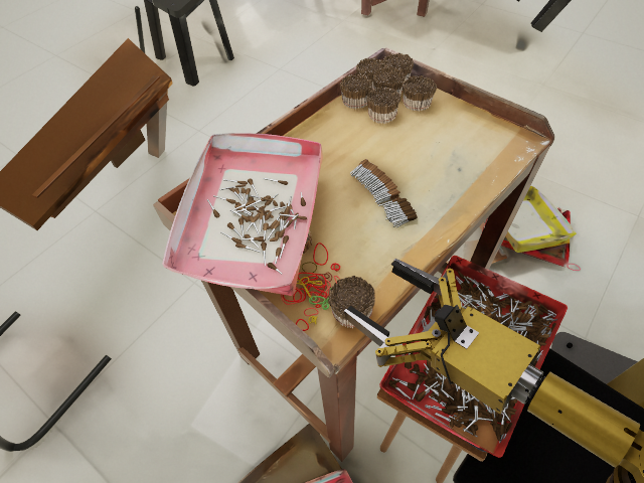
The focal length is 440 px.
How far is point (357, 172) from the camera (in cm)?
91.1
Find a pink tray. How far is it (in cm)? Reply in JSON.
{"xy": [193, 230], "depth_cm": 78.2}
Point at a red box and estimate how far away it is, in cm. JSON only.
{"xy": [491, 442], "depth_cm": 79.1}
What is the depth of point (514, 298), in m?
0.927
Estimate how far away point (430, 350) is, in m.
0.538
